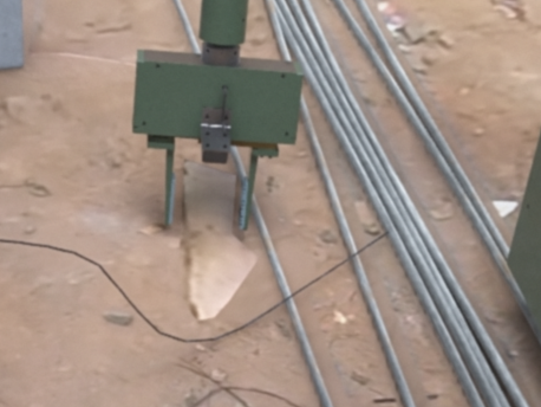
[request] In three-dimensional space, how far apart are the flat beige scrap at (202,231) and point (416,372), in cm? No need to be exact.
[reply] 27 cm
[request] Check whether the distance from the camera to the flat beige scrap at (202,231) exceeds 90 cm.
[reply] yes
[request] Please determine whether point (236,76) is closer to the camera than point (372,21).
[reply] yes
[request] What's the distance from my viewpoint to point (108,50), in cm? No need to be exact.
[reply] 177 cm
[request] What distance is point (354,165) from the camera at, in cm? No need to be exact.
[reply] 162 cm
